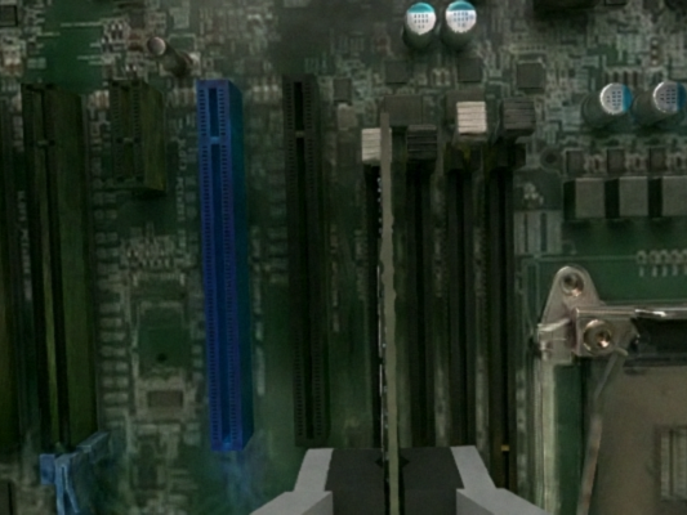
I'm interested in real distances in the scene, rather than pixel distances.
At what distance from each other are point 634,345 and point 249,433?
99 mm

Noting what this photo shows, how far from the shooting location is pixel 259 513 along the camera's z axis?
0.209 feet

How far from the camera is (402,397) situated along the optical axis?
0.113 meters

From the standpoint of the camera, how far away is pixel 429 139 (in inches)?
3.60

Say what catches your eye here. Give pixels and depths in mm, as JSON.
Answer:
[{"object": "memory stick", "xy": [392, 497], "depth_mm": 68}]

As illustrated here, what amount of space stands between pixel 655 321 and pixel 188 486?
0.421ft

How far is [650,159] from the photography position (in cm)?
10.6

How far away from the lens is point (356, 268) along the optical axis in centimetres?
11.3

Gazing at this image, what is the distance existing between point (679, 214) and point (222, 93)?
0.112m

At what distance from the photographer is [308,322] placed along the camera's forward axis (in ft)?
0.367

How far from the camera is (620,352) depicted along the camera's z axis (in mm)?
64

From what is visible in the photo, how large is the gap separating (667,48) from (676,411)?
0.302 feet

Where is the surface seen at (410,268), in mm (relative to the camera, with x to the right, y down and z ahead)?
(17, 3, 107)

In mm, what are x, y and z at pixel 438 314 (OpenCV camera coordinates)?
(25, 15, 112)

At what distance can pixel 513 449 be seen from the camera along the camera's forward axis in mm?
107
